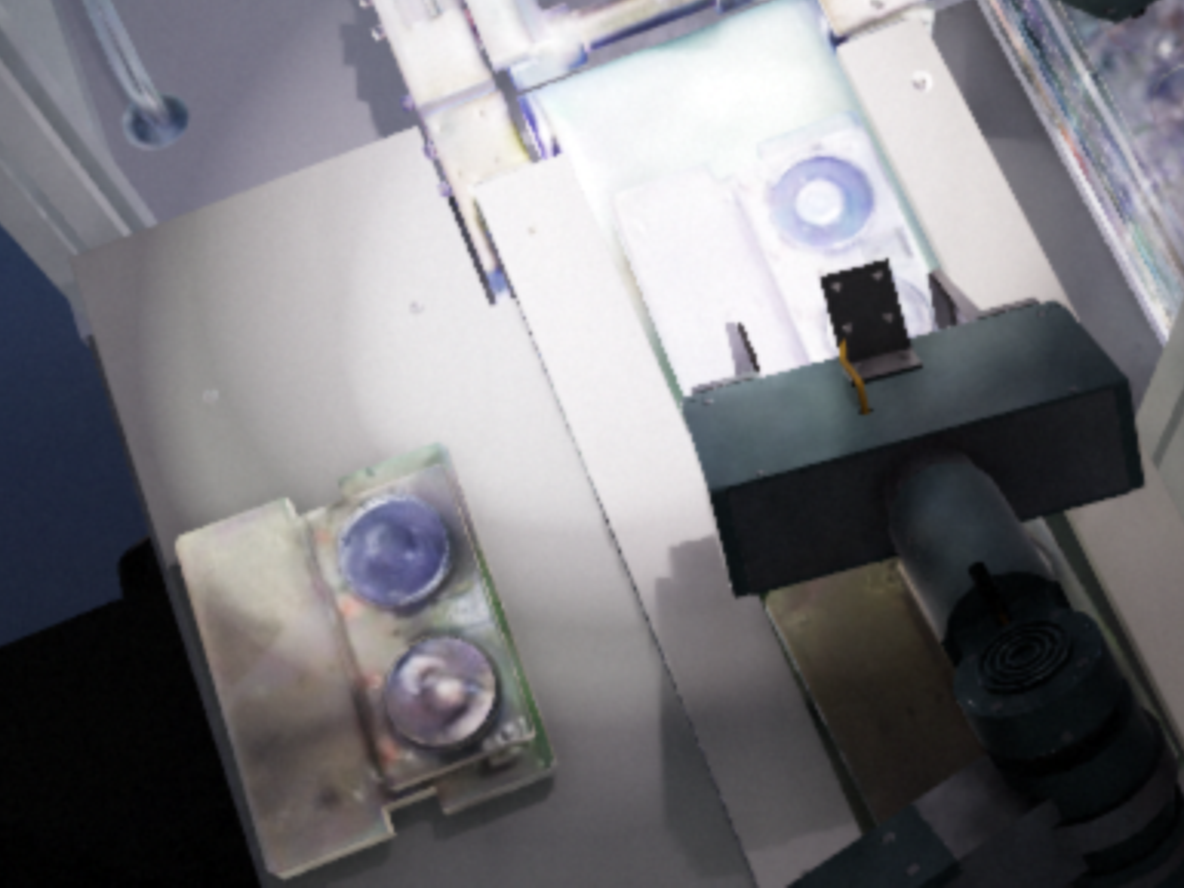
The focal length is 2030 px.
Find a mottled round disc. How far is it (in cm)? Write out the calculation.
Position in the image: (432, 671)
Edge pixels: (400, 730), (479, 651)
Span in pixels = √((479 - 400)² + (730 - 651)²) = 112 px
Actual span ≈ 4.5 cm
Depth = focal length × actual span / span in pixels = 2030 × 4.5 / 112 = 81.6 cm
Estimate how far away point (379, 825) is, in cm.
82.6
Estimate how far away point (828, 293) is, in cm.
75.5
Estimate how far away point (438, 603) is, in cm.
85.0
